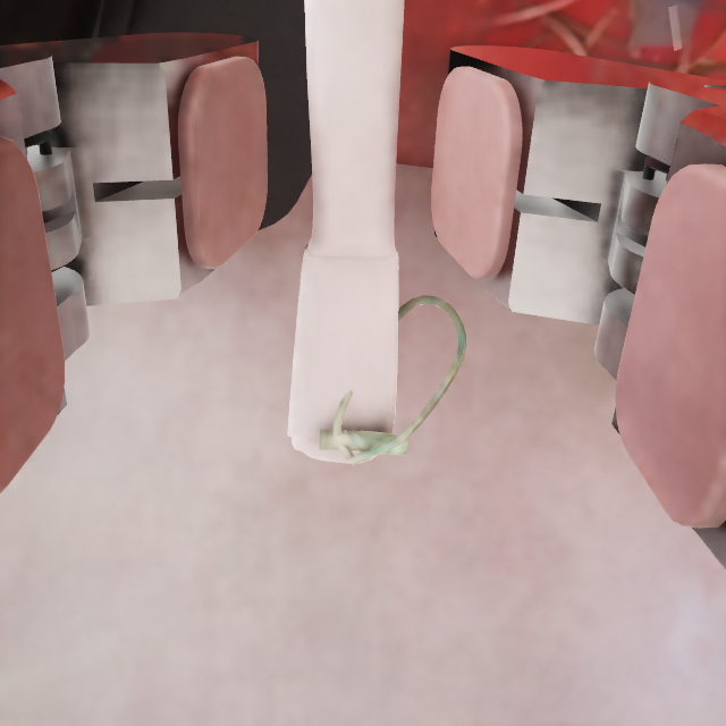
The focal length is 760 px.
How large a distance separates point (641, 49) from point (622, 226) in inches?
34.90

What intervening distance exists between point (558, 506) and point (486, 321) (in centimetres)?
22.8

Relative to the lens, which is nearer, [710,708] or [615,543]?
[710,708]

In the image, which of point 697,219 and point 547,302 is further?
point 547,302

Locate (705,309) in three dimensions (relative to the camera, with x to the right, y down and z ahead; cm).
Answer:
(2.8, -0.4, 6.3)

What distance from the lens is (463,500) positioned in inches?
28.93

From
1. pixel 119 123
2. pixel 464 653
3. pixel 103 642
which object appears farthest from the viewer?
pixel 464 653

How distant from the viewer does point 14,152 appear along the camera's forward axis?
0.067 meters

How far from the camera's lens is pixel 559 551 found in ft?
2.377

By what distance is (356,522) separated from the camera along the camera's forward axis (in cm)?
70.1

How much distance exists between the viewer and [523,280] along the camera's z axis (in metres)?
0.112

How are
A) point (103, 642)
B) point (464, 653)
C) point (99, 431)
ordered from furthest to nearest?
1. point (99, 431)
2. point (464, 653)
3. point (103, 642)

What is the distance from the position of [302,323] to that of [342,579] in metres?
0.561

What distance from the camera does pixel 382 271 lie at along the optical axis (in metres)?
0.141

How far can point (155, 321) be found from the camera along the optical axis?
78.1cm

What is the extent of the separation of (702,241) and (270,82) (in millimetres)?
565

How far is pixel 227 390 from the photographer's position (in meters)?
0.752

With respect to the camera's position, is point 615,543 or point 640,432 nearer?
point 640,432

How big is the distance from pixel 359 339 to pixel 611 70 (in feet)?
0.212

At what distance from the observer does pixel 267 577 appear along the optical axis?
656 millimetres

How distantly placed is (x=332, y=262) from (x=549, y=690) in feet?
2.018

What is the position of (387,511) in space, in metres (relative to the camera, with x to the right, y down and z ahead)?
(0.023, 0.139, 0.713)

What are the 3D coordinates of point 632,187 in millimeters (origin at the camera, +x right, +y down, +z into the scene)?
(33, -22, 93)
